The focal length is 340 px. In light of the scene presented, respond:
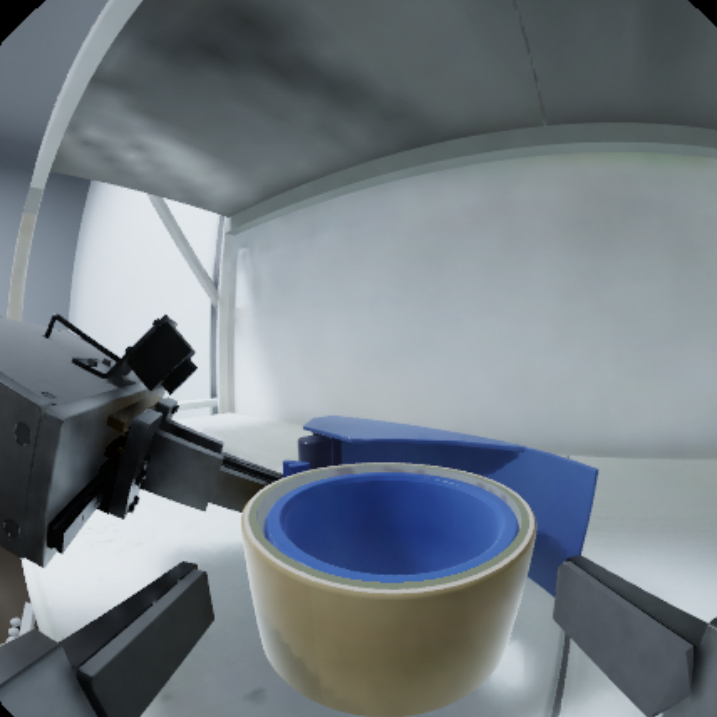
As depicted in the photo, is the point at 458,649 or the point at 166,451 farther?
the point at 166,451

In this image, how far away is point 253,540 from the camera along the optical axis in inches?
2.70

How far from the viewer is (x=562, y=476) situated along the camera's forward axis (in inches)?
3.90

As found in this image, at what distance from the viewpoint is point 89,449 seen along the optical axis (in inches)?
2.95

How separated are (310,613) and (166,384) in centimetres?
10.4

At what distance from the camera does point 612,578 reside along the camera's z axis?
0.146 feet

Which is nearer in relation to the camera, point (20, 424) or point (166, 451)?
point (20, 424)

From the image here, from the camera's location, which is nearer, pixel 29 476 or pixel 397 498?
pixel 29 476

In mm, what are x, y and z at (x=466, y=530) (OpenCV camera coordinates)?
(38, 60, 105)

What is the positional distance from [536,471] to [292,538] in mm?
92

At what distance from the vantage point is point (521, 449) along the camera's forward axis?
119 mm

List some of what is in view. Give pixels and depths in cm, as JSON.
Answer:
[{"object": "tan tape roll", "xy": [304, 607], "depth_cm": 5.5}]

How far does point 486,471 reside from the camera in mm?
135

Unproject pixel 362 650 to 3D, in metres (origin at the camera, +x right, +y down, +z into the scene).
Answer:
(0.000, 0.059, 0.050)

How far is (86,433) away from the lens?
0.228 ft

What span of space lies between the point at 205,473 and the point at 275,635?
7.3cm

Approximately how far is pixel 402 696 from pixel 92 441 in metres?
0.11

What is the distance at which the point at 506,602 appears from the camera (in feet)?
0.19
